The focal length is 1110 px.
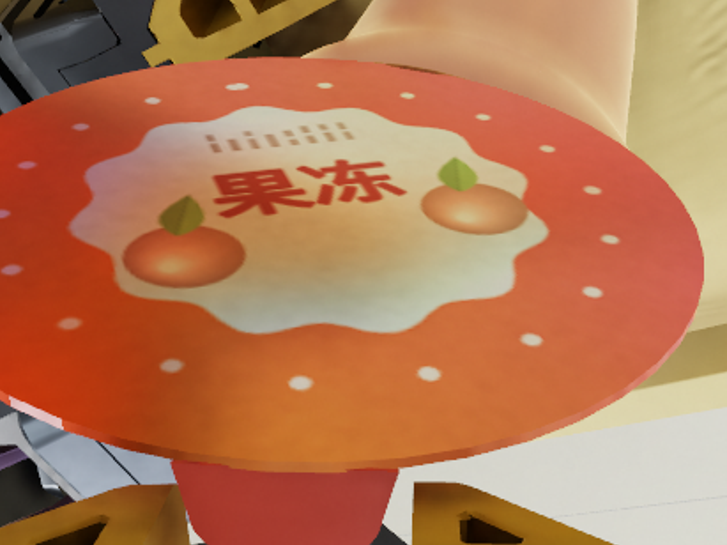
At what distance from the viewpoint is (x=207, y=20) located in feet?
0.71

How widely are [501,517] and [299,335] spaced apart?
2.6 centimetres

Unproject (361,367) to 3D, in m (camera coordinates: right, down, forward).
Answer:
(0.000, 0.008, 0.098)

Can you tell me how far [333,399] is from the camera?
0.09 m

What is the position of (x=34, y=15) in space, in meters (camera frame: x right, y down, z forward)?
(-0.063, -0.049, 0.213)

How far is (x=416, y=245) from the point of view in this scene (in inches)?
4.57

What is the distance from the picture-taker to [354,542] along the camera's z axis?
9.4 cm

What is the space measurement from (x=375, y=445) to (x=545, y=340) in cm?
2.2

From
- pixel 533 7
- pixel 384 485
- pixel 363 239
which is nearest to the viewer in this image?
pixel 384 485

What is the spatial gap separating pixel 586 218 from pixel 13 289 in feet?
0.20

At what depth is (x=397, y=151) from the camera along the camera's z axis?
13.5 cm

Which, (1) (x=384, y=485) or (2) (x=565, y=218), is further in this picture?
(2) (x=565, y=218)

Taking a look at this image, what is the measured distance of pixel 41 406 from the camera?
0.300 feet

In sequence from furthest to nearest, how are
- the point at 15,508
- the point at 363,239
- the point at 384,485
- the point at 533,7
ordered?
the point at 15,508 > the point at 533,7 > the point at 363,239 > the point at 384,485

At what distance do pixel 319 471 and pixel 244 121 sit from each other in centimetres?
6.4

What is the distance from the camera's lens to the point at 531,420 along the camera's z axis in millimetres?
93

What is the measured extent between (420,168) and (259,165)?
0.02m

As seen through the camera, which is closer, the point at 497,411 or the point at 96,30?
the point at 497,411

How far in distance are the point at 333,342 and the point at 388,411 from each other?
0.01 meters

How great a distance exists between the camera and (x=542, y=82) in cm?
16.8

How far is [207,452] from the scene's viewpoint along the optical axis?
8.7cm

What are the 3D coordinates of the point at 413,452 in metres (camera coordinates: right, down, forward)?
(0.004, 0.014, 0.089)

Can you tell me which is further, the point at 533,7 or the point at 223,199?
the point at 533,7
